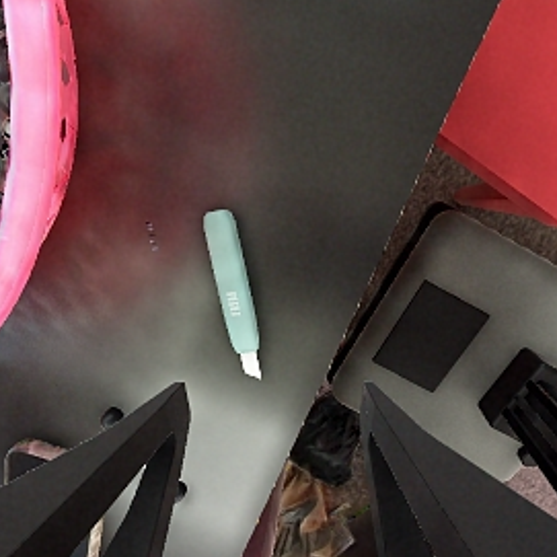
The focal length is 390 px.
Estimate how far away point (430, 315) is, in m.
0.776
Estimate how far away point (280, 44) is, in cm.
19.3
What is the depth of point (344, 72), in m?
0.194
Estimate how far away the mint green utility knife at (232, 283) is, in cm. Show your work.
Actual span ~ 10.1 cm
Endpoints: (216, 211), (253, 375)
Span in pixels = sqrt((253 - 216)**2 + (375 - 211)**2) = 168 px
Distance = focal length * actual span / span in pixels = 390 * 10.1 / 168 = 23.4 cm
